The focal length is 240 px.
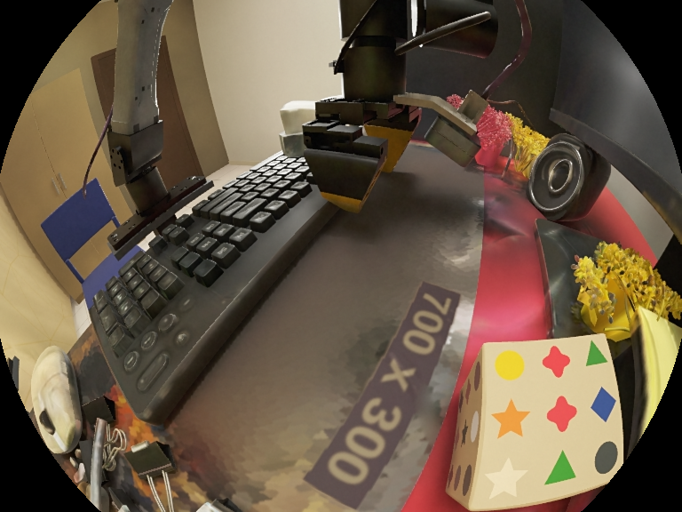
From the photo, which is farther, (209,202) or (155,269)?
(209,202)

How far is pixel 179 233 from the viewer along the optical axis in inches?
7.52

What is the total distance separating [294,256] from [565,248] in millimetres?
239

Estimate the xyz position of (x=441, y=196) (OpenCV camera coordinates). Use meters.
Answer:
(0.109, -0.064, 0.240)

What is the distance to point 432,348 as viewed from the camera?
0.121 metres

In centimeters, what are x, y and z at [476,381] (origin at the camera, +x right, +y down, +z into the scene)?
(4.7, 4.3, 6.7)

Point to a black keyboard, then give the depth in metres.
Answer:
(150, 305), 0.126 metres

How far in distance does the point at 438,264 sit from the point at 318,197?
4.78 inches

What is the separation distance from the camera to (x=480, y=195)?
9.37 inches

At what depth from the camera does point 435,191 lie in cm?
24.9

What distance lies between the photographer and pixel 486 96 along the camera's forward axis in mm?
149

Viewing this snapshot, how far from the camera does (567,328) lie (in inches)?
3.98

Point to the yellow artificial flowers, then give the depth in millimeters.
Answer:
[607,305], 56 millimeters

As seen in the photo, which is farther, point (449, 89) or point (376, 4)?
point (449, 89)

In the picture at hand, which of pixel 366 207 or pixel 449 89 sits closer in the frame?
pixel 366 207

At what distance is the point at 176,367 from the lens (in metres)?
0.101

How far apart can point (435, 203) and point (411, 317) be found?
0.141 meters

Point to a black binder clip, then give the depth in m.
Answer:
(159, 460), 0.069 m

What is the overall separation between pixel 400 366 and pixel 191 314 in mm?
129

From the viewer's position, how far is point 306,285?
0.167 m
